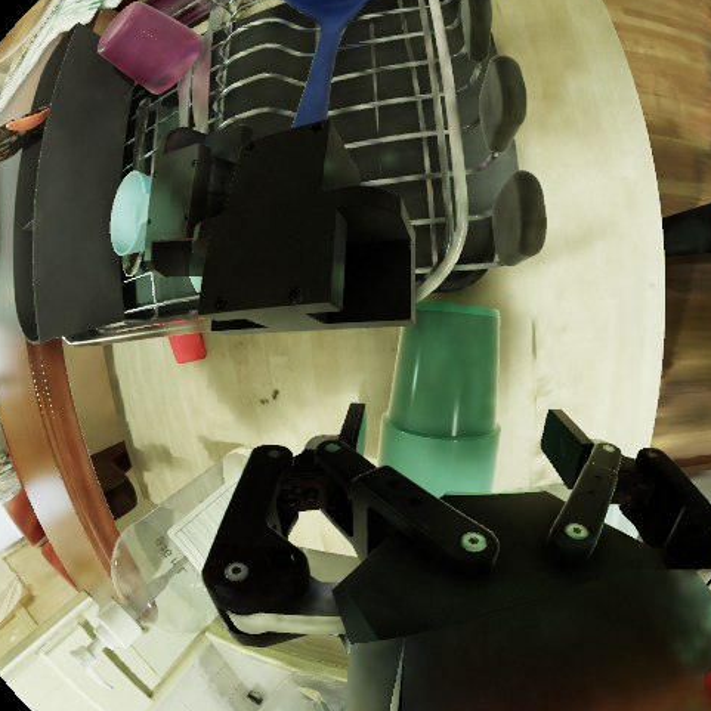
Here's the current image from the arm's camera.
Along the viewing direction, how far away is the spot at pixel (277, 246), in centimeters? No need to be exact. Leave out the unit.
12
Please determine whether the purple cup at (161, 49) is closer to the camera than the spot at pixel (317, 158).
Nope
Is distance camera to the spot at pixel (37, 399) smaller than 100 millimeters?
Nope
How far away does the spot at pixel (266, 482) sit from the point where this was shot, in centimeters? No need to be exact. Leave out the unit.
9
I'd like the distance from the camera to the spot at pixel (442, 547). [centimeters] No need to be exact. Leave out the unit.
6
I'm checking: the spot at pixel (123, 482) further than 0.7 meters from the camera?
Nope
